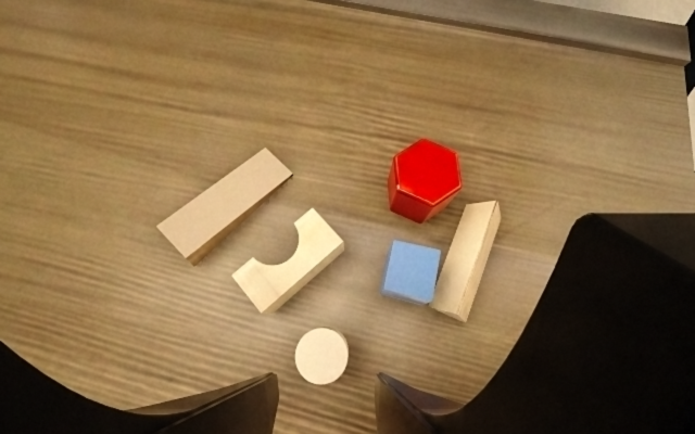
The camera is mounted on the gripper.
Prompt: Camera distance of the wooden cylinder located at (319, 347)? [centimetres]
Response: 19.1 cm

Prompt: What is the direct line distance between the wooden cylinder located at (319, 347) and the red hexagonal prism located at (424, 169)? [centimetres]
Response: 11.6 cm

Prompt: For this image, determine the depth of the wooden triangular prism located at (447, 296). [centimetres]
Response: 21.5 cm

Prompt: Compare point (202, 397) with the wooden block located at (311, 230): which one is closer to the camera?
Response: Point (202, 397)

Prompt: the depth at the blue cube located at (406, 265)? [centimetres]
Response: 20.2 cm

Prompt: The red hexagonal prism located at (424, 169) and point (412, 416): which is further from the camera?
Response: The red hexagonal prism located at (424, 169)

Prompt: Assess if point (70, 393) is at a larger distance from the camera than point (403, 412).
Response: No

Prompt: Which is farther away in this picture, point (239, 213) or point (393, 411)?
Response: Point (239, 213)

